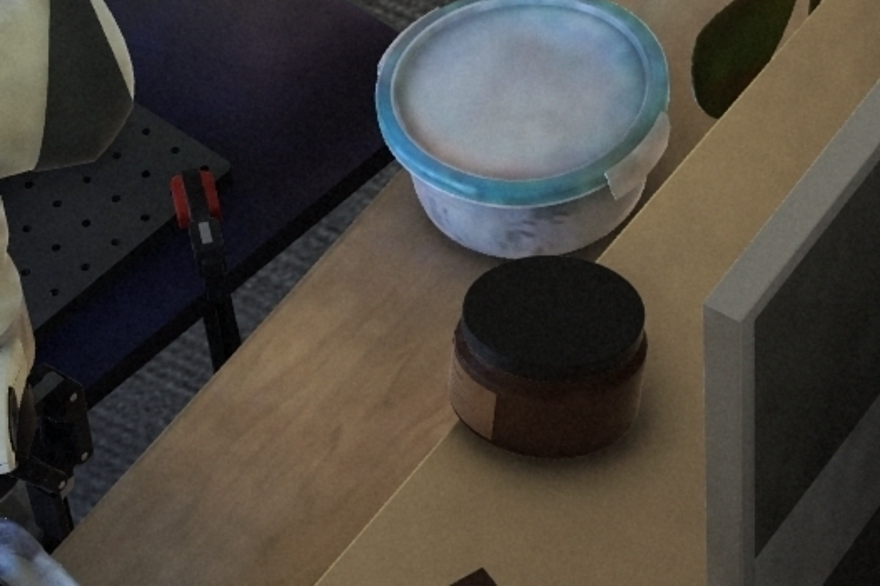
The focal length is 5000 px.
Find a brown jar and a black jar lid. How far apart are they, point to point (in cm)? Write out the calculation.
Brown jar: at (498, 399), depth ≈ 182.7 cm
Black jar lid: at (570, 296), depth ≈ 182.6 cm
Offset in the image plane ≈ 4.6 cm
Depth offset = 182.7 − 182.6 = 0.1 cm
Total distance = √(offset in the image plane² + depth offset²) = √(4.6² + 0.1²) = 4.6 cm
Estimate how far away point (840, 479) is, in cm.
161.0
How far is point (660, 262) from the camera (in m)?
1.91
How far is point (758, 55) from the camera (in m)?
2.05
